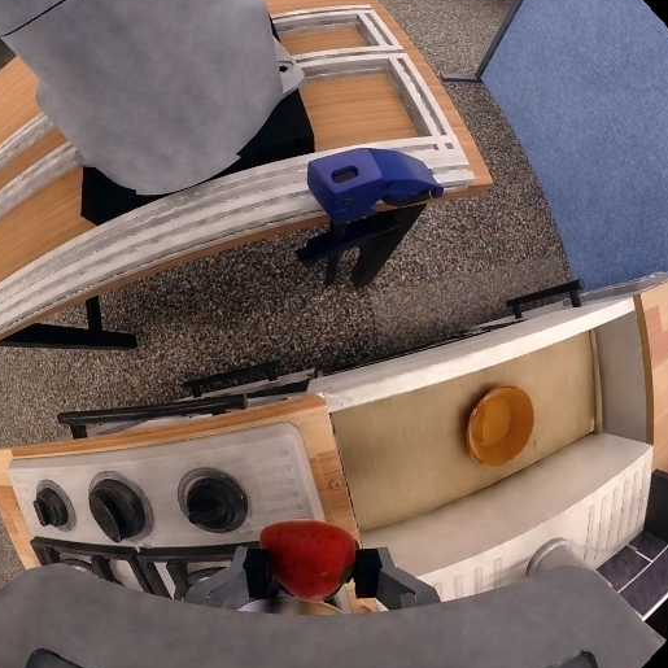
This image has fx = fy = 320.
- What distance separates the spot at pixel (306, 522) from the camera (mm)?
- Approx. 124mm.
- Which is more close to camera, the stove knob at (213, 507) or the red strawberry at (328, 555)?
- The red strawberry.
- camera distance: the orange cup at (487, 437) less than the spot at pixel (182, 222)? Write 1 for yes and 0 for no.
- 0
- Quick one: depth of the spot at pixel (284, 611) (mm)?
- Approx. 140mm.
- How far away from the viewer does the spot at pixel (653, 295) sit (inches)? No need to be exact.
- Approx. 9in.
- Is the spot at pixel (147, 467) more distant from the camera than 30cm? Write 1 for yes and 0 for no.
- 0
